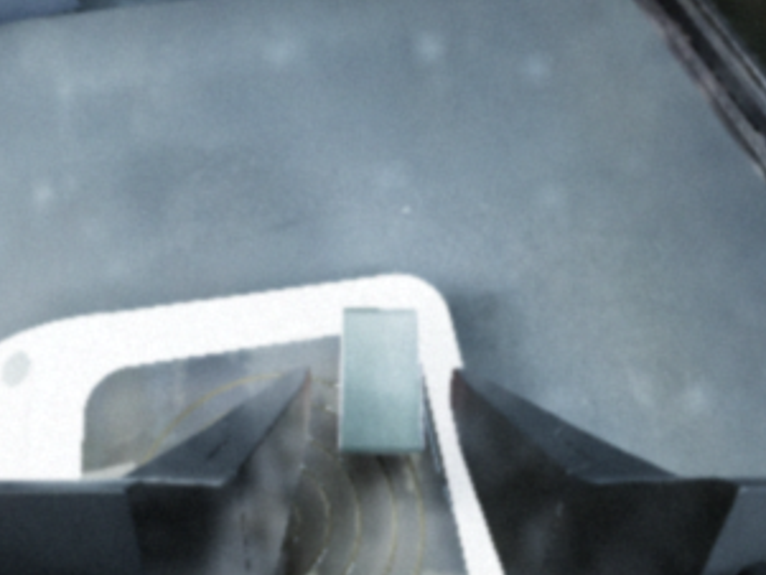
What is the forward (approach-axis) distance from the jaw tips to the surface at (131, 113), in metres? About 0.147m along the axis.
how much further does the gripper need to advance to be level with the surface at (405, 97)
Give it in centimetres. The surface at (405, 97) is 15.9cm ahead.
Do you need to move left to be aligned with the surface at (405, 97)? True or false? false
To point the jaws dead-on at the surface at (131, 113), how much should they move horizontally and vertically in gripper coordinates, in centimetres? In the tool frame, pointing the fingers straight at the surface at (131, 113) calls for a shift of 12.5cm left and 8.1cm up.
